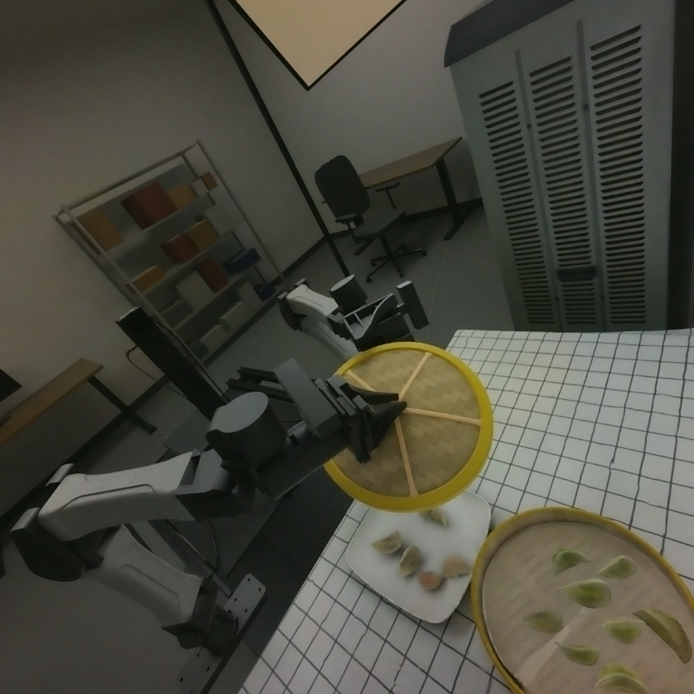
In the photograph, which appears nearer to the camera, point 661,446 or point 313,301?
point 661,446

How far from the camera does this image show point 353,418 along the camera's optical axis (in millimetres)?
396

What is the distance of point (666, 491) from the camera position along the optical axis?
22.70 inches

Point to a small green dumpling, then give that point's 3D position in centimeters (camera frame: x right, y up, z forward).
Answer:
(621, 566), at (37.2, -29.7, 48.9)

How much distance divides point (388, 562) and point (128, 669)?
1.687 meters

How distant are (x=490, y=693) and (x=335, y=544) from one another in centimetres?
34.9

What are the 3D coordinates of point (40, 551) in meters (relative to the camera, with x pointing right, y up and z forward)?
(-0.367, -0.245, 0.432)

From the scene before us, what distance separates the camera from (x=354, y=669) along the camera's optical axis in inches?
22.71

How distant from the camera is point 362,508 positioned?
79.4 cm

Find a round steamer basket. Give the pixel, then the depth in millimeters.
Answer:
[539,513], 573 millimeters

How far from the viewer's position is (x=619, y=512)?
22.96 inches

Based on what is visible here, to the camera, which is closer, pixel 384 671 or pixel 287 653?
pixel 384 671

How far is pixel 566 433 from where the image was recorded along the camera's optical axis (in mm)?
722

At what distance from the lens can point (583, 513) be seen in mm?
538

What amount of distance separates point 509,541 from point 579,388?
1.269ft

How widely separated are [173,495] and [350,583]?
448mm

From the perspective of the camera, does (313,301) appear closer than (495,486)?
No

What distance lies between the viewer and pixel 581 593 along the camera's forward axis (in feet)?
1.617

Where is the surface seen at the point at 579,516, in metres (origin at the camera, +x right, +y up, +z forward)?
(0.354, -0.259, 0.551)
